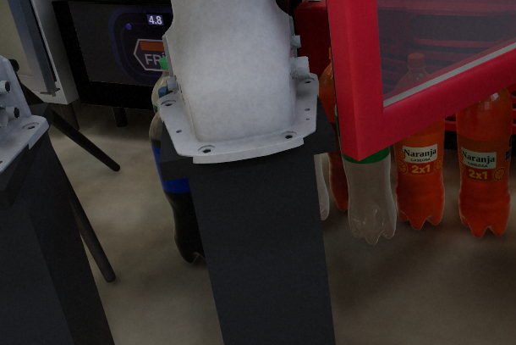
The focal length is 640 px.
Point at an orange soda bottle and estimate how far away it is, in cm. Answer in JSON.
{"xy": [494, 126], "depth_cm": 106.8}
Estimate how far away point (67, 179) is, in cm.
117.3
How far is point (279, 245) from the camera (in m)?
0.752
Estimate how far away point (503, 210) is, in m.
1.152
